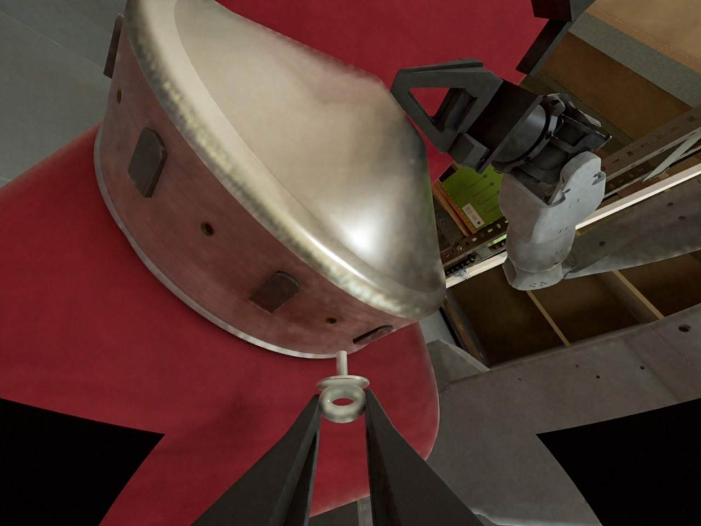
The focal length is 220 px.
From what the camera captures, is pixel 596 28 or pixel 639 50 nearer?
pixel 639 50

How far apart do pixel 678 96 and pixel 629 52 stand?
0.441 ft

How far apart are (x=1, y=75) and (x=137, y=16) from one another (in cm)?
87.5

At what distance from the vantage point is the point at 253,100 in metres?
0.109

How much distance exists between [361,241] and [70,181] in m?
0.169

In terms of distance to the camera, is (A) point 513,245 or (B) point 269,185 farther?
(A) point 513,245

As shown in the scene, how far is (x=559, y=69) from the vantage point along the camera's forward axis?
2.190 ft

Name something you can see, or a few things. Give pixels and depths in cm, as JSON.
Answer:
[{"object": "small off-white ring peg", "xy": [352, 392], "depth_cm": 10.6}]

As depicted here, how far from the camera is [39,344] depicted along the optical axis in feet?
0.297

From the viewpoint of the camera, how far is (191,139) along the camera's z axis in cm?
8.9

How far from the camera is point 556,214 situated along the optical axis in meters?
0.297

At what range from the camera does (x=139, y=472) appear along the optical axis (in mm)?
96

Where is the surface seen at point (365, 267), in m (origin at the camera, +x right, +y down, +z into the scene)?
(0.008, 0.002, 0.121)

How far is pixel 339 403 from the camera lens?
0.182 m

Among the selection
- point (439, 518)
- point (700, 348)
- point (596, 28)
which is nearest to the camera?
point (439, 518)

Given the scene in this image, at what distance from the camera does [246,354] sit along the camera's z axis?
148 millimetres

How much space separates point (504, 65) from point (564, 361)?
511 mm

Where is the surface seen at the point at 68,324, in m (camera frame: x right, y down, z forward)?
(-0.125, 0.027, 0.098)
